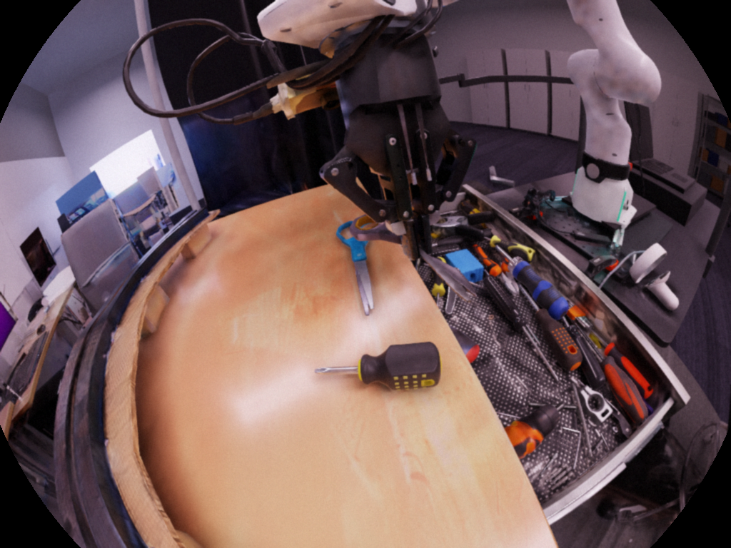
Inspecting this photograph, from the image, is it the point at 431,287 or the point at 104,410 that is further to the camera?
the point at 431,287

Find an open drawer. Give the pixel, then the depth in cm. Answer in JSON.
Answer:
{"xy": [585, 295], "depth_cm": 31.4}

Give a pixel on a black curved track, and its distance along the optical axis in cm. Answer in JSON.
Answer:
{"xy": [88, 391], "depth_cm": 13.0}

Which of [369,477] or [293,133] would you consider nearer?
[369,477]

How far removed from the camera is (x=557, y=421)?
0.678 feet

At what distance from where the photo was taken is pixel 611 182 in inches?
15.38

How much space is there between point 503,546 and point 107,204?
1.599 meters

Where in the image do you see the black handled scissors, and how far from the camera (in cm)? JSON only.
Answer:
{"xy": [444, 268], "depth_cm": 20.8}

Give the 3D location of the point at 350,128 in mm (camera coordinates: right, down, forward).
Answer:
(-11, -101, 170)

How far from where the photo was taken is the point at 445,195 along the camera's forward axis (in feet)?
0.679

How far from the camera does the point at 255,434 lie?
0.178 m

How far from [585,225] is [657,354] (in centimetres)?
40.0

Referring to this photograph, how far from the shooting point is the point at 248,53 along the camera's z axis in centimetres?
67.9

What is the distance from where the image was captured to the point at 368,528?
0.379ft

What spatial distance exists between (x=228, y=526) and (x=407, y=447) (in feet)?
0.478

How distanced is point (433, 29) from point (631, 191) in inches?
25.99

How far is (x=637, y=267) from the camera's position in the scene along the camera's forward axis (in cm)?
30.8

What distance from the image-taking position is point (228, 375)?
22.7 cm

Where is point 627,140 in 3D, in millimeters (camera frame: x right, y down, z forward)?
(538, -274, 322)

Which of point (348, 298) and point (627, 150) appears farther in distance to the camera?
point (627, 150)
